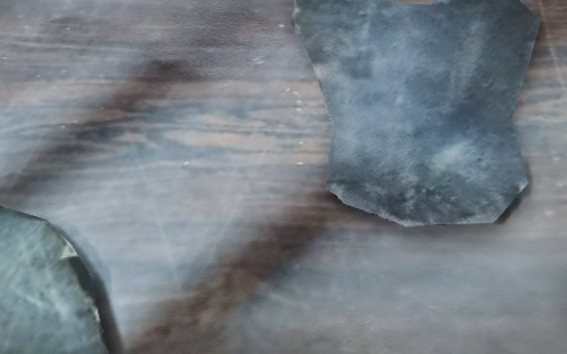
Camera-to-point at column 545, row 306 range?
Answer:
384 millimeters
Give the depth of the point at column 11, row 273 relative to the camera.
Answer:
447 millimeters
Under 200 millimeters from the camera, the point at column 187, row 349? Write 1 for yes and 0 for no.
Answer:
0
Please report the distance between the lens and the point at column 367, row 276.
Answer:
412 millimeters
